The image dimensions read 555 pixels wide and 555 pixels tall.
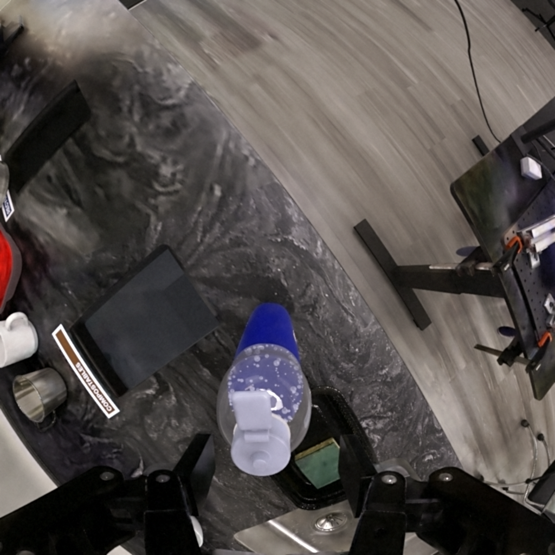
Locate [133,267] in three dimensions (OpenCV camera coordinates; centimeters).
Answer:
(-21.4, -1.5, 37.7)

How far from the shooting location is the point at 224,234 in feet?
1.24

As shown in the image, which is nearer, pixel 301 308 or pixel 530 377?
pixel 301 308

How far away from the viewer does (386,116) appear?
1.23m

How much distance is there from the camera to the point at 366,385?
386 millimetres

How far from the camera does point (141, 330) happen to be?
0.79 m

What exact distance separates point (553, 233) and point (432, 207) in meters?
0.95

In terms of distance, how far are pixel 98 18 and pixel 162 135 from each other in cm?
46.9

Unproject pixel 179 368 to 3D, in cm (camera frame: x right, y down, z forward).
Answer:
(-14.6, 13.5, 38.2)

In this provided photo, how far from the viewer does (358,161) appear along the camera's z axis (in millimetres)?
1239

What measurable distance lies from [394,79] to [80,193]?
5.410 ft

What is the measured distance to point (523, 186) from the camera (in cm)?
42.2

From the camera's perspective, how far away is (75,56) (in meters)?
0.36

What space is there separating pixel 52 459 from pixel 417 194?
5.353 feet

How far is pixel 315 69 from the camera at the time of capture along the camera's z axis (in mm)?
1220

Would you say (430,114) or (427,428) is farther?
(430,114)

